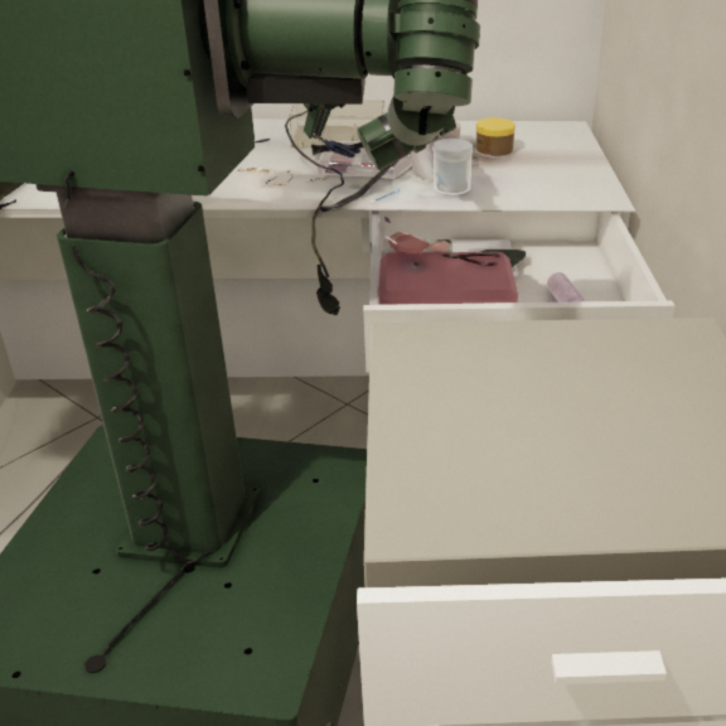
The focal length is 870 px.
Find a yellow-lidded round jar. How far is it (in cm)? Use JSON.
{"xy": [492, 148], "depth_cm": 181.6}
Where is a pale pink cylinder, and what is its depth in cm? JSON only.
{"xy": [565, 295], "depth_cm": 147.8}
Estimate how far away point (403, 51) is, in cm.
95.3
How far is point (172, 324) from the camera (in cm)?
115.0
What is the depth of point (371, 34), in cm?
94.0
